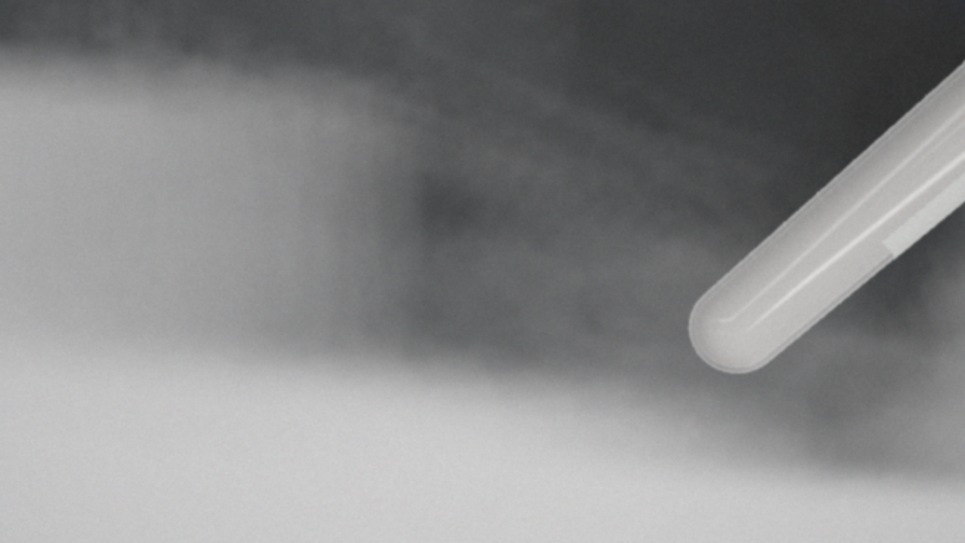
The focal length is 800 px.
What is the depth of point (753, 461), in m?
0.148
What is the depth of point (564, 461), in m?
0.149
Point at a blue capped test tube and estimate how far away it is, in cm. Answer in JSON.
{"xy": [847, 213], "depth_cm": 12.0}
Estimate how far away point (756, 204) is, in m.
0.134
